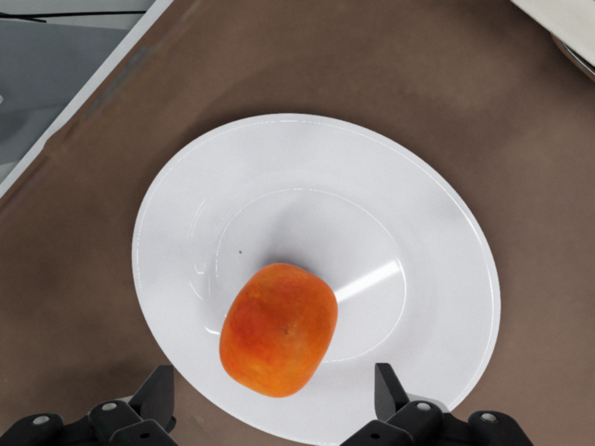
How far back from the lens is the orange fruit at 255,330? 21.5 cm
is the point at 160,412 more distant from the lens than the point at 61,147 No
Please tell me the depth of the point at 129,137 as seen from the camera. 28.1 cm
Which has more distance from the camera: the point at 590,25 or the point at 162,195? The point at 162,195
distance from camera to the point at 205,389? 30.1 cm
